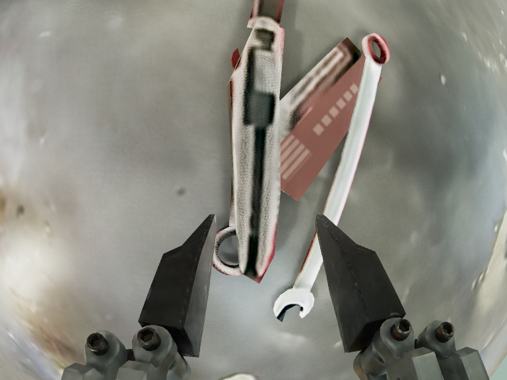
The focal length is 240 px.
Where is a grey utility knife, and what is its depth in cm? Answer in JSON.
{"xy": [266, 45], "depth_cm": 10.7}
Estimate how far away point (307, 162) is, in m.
0.141
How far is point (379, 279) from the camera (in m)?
0.061
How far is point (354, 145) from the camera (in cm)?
14.3
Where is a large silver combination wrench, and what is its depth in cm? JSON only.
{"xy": [356, 141], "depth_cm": 14.3}
